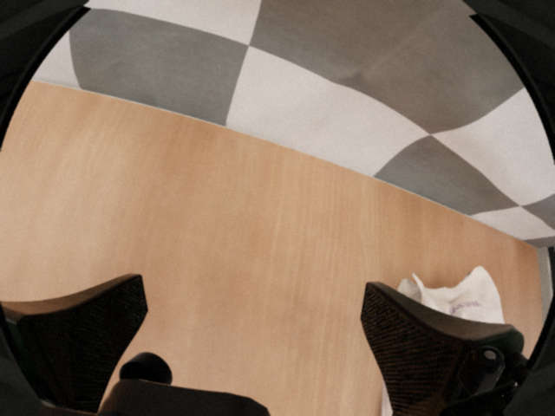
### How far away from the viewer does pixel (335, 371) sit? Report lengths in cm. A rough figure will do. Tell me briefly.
20 centimetres.

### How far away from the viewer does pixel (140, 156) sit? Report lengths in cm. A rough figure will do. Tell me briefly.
21 centimetres.

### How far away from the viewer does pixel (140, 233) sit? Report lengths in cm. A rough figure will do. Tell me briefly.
19 centimetres.

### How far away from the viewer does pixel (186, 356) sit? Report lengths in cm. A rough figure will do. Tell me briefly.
17 centimetres.

